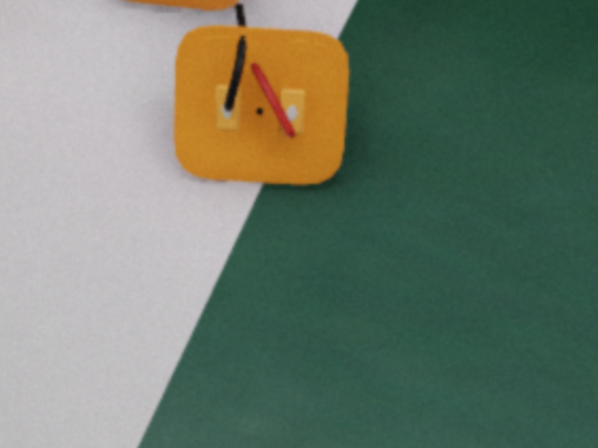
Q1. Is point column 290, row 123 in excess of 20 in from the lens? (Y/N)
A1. N

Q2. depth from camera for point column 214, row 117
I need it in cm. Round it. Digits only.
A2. 21

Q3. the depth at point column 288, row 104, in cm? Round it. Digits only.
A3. 21

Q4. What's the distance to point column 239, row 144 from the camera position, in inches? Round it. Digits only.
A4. 9

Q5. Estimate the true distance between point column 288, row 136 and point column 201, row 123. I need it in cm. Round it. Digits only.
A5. 2

